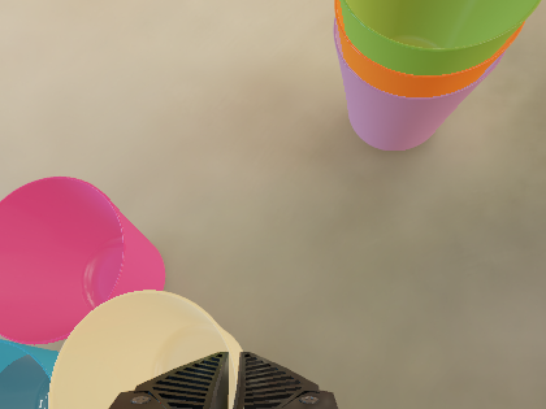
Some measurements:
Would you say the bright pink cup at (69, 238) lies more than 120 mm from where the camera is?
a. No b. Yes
b. Yes
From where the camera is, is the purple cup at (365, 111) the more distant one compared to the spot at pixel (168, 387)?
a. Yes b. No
a. Yes
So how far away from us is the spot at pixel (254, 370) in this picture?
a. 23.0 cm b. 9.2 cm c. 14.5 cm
c. 14.5 cm
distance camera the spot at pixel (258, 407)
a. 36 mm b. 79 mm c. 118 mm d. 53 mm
c. 118 mm
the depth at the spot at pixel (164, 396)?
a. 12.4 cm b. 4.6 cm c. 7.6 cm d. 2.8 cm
a. 12.4 cm
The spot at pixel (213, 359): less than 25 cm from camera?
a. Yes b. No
a. Yes
